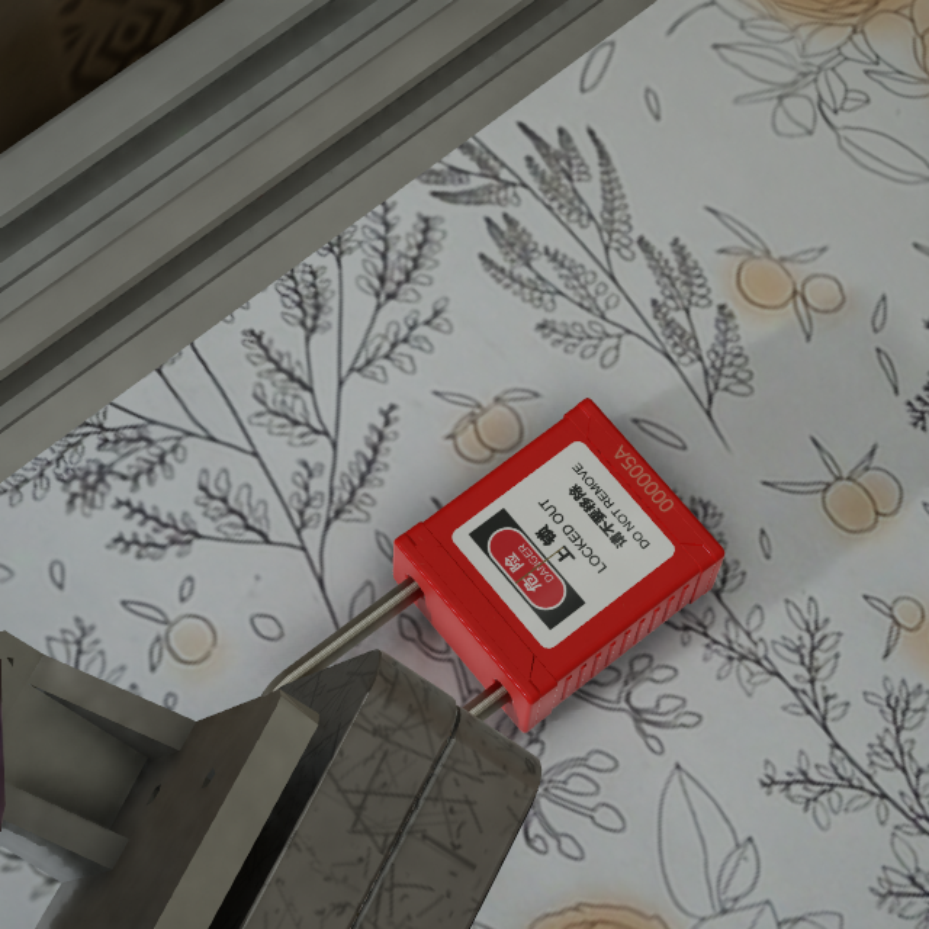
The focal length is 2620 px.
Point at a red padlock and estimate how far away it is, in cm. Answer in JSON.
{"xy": [495, 579], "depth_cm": 45.9}
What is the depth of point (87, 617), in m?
0.475
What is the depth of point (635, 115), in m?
0.517
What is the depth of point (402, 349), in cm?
49.7
